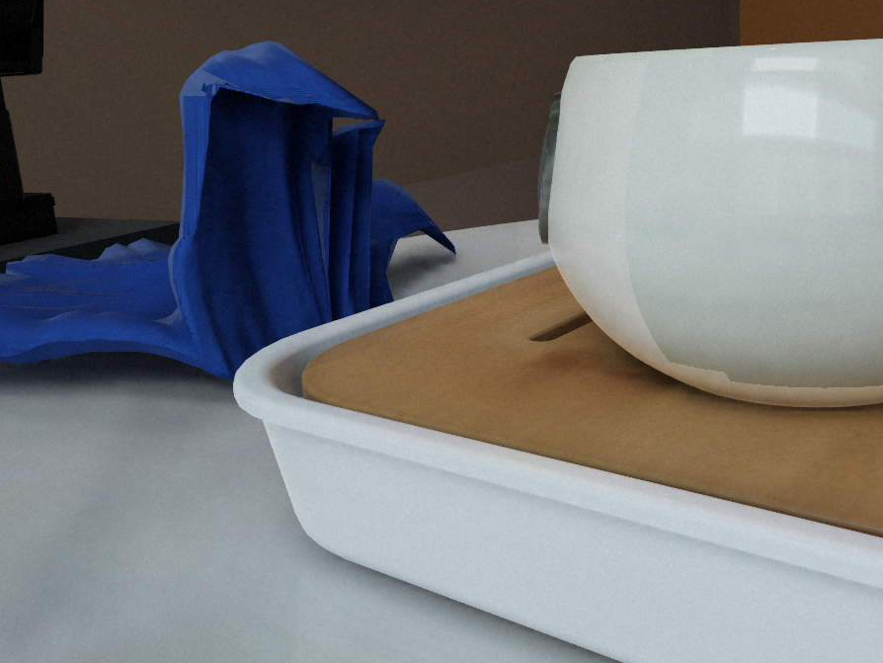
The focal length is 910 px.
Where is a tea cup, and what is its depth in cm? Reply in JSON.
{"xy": [878, 241], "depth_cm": 8.4}
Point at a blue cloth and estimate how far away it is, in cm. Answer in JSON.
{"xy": [250, 164], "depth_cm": 18.5}
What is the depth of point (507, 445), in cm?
9.9
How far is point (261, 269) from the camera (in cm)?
19.0
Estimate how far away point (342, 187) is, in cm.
20.8
